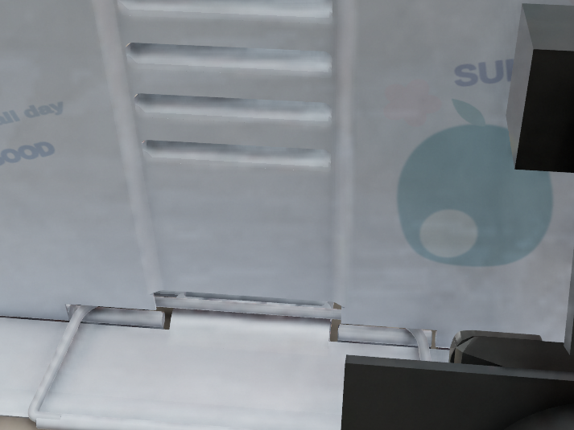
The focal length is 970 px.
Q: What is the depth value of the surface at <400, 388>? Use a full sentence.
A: In this image, the depth of the surface at <400, 388> is roughly 19.2 cm.
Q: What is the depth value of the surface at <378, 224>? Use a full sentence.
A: In this image, the depth of the surface at <378, 224> is roughly 27.4 cm.
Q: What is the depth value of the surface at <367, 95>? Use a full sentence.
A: In this image, the depth of the surface at <367, 95> is roughly 24.3 cm.
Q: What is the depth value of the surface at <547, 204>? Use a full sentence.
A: In this image, the depth of the surface at <547, 204> is roughly 26.2 cm.
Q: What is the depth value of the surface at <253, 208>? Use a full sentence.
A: In this image, the depth of the surface at <253, 208> is roughly 27.8 cm.
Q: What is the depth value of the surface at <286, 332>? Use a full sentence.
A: In this image, the depth of the surface at <286, 332> is roughly 31.3 cm.
